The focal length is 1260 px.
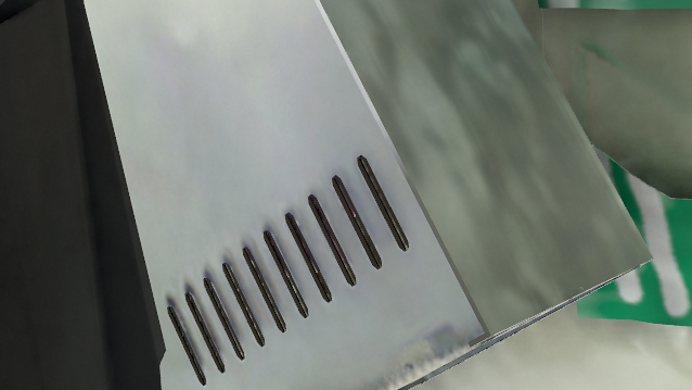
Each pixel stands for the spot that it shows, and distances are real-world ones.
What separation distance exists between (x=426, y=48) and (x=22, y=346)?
10.2 centimetres

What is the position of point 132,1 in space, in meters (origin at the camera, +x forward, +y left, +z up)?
(0.230, 0.039, 0.035)

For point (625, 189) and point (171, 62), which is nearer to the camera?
point (625, 189)

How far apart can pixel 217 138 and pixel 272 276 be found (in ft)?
0.09

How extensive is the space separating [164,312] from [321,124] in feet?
0.21

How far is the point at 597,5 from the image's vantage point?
0.17 m

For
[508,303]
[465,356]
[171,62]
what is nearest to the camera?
[508,303]

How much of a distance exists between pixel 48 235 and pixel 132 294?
0.040 ft

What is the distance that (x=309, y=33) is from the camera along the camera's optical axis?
19.8 cm

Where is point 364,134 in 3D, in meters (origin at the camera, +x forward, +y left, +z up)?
(0.194, -0.003, 0.009)

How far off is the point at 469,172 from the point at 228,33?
0.08 m

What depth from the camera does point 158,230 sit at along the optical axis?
24.0 centimetres

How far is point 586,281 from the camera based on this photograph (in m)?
0.15

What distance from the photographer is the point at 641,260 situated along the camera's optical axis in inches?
6.26

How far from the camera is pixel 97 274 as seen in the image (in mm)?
66

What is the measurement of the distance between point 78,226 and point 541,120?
10.4 cm

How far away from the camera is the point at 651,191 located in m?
0.19

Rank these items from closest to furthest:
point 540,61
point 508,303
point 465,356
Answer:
point 508,303
point 540,61
point 465,356

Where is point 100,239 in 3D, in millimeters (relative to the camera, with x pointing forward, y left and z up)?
(66, 13, -2)

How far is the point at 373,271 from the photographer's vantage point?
0.656 feet

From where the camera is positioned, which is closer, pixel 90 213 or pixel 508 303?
pixel 90 213

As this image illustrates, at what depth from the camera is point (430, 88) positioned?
0.15 metres

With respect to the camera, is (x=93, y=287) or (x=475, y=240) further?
(x=475, y=240)
